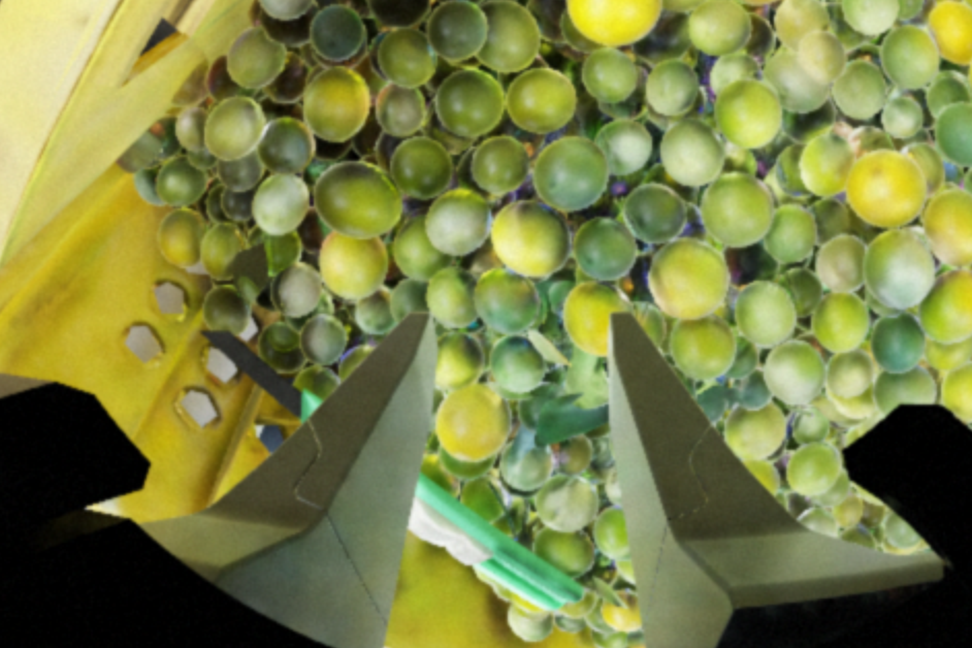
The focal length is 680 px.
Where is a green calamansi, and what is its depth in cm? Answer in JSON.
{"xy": [768, 314], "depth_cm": 20.5}
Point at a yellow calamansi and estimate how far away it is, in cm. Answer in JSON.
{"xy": [351, 263], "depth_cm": 22.1}
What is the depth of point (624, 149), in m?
0.195
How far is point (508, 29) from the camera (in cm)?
18.8
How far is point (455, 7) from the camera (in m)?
0.180
